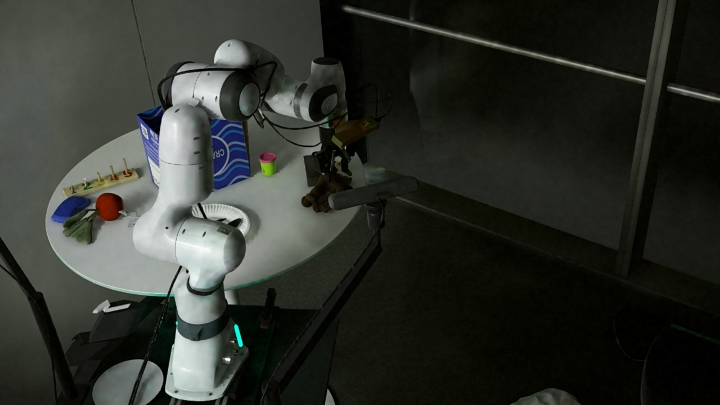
Q: Which object lies further away from the lens, the wooden numbered peg board at <115, 179> or the spot at <295, 328>?
A: The wooden numbered peg board at <115, 179>.
Q: what's the real distance the spot at <412, 347> to the spot at <131, 101>
A: 144 centimeters.
Q: distance camera the radish plush toy at <75, 229>
A: 223 centimeters.
Q: Tell me how far into the scene the spot at <412, 347> sits, measured from the camera.
A: 331 centimeters.
Q: Which is nearer in depth, the spot at <375, 211> or the spot at <179, 36>?
A: The spot at <375, 211>.
Q: Would the spot at <605, 352> be more than 600 centimeters from the camera in this shot? Reply YES or NO.
A: NO.
